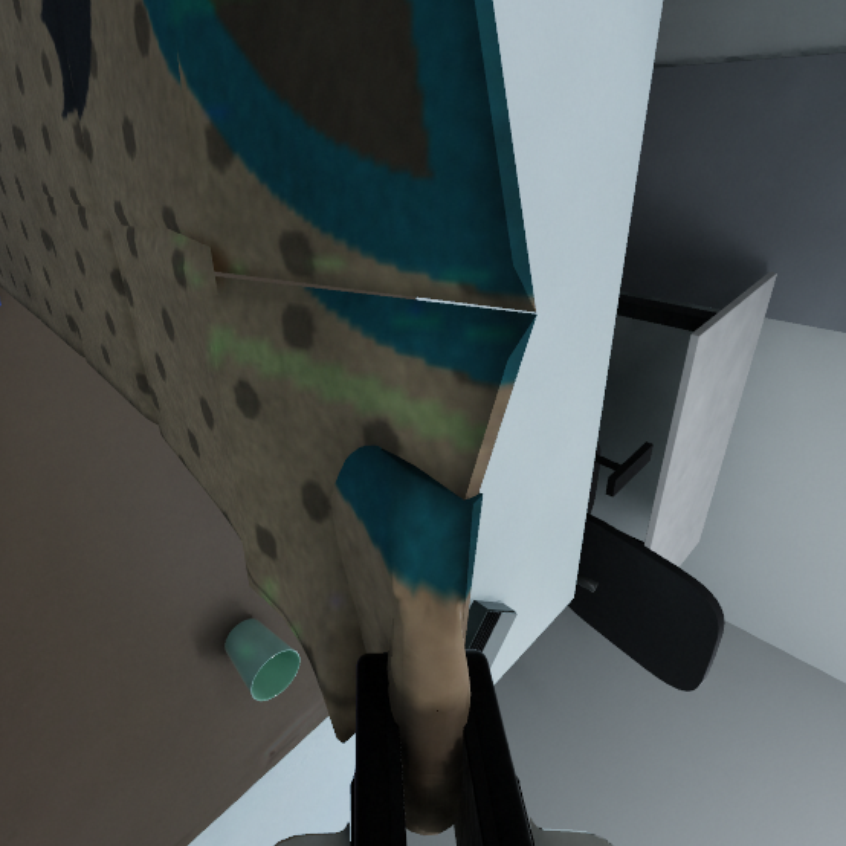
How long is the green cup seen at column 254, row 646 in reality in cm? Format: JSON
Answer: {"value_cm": 10.7}
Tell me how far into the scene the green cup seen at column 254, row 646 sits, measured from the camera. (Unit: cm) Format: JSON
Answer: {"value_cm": 73.5}
